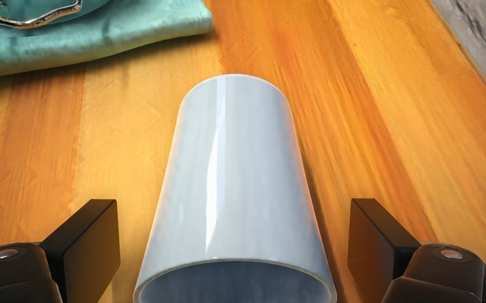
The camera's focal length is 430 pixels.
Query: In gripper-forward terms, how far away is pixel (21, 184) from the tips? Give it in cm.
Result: Measured along the approach axis, the fingertips are short of pixel (21, 184) by 2.3 centimetres.
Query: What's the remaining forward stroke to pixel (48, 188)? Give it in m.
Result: Counting only the direction the gripper points, pixel (48, 188) is ahead of the jaw tips by 0.022 metres.
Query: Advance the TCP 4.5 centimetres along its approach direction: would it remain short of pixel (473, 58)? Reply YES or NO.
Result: YES
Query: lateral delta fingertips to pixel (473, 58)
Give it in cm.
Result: The left-right offset of pixel (473, 58) with respect to the end effector is 10.5 centimetres right.
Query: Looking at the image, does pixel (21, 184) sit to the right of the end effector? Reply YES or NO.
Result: NO
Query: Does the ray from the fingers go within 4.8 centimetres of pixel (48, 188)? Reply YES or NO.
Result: NO
